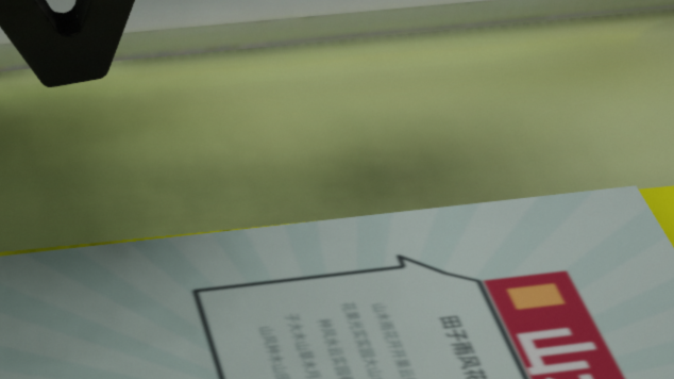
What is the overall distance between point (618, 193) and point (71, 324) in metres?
0.126

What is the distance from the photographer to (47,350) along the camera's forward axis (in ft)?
1.518

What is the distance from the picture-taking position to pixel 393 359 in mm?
463

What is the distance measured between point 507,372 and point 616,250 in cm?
5.0

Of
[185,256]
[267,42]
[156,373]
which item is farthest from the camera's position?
[267,42]

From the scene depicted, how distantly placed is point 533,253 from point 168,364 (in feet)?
0.277

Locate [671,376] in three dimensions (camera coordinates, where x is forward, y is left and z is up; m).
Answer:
(0.460, -0.065, -0.037)

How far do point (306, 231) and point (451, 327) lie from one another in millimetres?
44

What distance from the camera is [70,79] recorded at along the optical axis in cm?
52.2

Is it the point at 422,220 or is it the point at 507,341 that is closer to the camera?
the point at 507,341

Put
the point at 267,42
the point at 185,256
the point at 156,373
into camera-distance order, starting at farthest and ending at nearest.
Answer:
1. the point at 267,42
2. the point at 185,256
3. the point at 156,373

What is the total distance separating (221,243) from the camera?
1.624ft

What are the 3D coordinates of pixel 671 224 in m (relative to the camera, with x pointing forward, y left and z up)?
(0.528, -0.075, -0.008)

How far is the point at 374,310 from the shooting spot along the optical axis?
47.6 cm

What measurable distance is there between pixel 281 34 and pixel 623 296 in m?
0.156

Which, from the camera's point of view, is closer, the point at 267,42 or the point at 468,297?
the point at 468,297

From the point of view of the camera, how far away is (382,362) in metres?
0.462

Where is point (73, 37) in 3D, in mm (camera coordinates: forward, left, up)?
(514, 58, 33)

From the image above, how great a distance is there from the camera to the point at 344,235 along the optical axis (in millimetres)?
498

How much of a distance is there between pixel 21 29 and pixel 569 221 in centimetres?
12.5

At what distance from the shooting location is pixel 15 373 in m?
0.456

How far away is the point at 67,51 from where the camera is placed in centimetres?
51.6

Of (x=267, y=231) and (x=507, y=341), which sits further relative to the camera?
(x=267, y=231)
